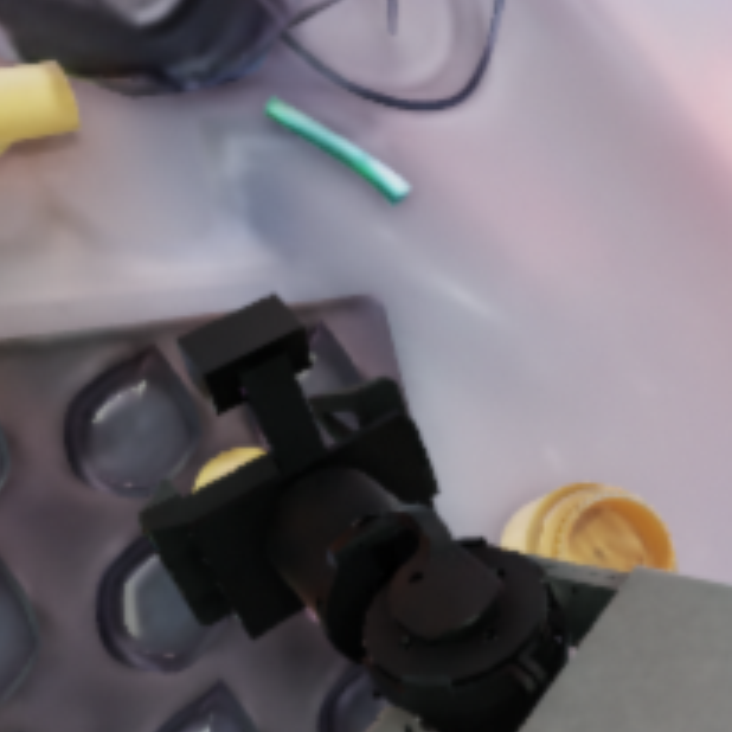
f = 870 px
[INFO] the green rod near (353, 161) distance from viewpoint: 0.618 m
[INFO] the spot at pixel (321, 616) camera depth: 0.329 m
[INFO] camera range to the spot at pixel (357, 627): 0.332 m
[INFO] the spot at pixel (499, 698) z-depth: 0.253 m
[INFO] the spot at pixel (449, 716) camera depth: 0.256 m
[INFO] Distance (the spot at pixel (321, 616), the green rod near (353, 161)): 0.370 m
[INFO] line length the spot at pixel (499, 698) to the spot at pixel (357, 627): 0.090 m
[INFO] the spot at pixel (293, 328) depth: 0.347 m
